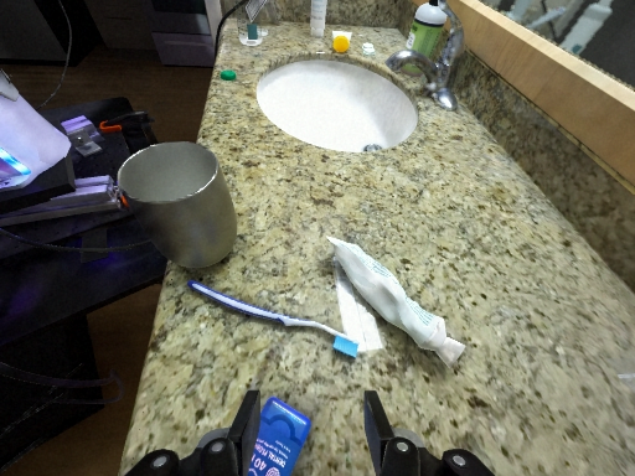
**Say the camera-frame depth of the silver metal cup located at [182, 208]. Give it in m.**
0.205 metres

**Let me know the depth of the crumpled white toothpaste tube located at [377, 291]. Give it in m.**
0.262 metres

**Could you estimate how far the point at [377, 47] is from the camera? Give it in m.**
0.733 metres

